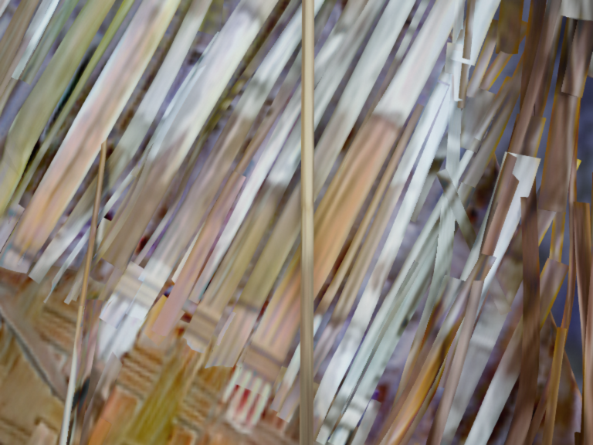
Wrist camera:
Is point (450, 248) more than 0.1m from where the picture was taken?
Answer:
yep
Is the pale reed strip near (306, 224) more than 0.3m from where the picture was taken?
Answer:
nope
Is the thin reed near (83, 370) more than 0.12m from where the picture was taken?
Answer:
yep
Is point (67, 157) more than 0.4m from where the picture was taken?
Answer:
nope
